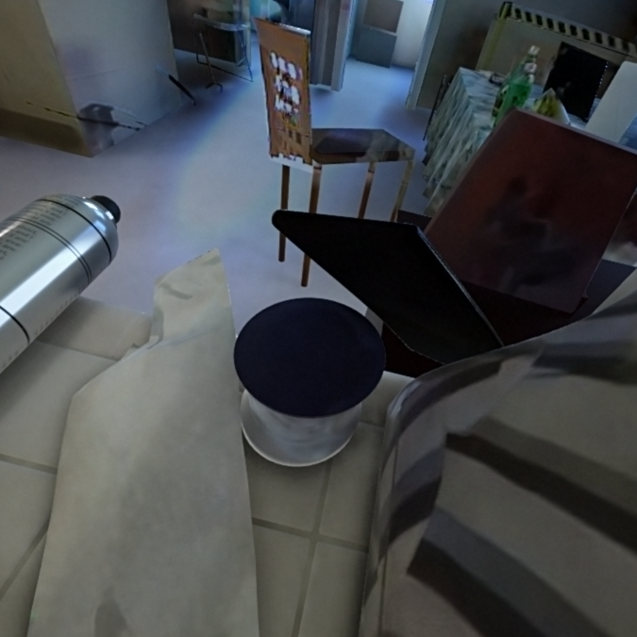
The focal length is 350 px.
What distance separates the black slab at [394, 282] from the camera?
~158 mm

Report the depth value at the white paper sheet at [165, 424].
~158 mm

Which is at less depth: the surface at [168, 406] or the dark-topped whitish cylinder at [320, 400]?
the dark-topped whitish cylinder at [320, 400]

What distance is the surface at [176, 450] from the camera at?
~149 mm

How much more distant from the viewpoint is the surface at [445, 347] than the surface at [562, 628]?
~124 mm

Estimate depth: the surface at [500, 587].
~92 mm

